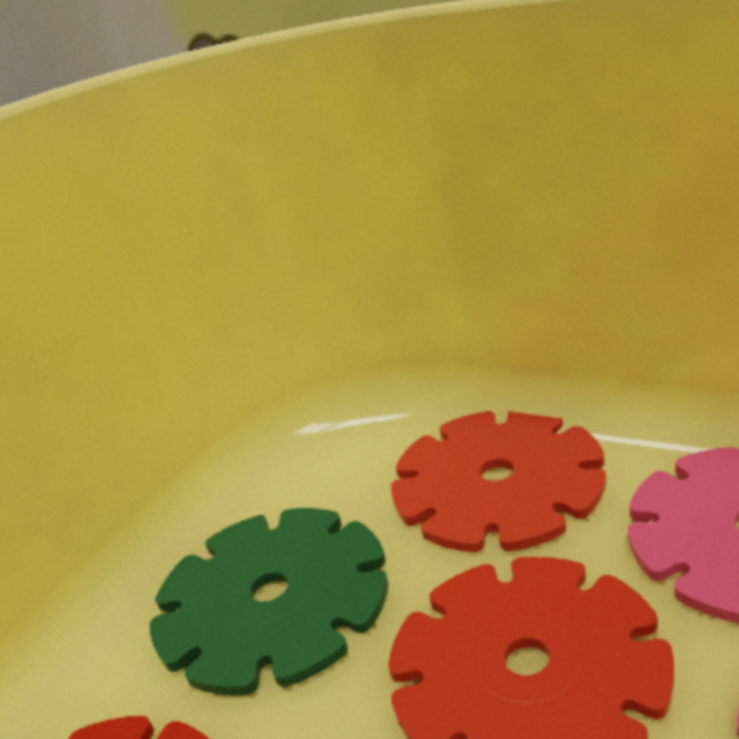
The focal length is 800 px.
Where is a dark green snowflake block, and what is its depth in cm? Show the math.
Location: (314, 602)
Endpoints: (158, 657), (380, 546)
Apparent size = √((380 − 158)² + (657 − 546)²) = 248 px
Physical size ≈ 3.3 cm
Depth = focal length × physical size ÷ apparent size = 800 × 3.3 ÷ 248 = 10.6 cm
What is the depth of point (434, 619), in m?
0.10
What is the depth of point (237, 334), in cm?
13.4
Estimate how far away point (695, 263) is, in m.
0.12
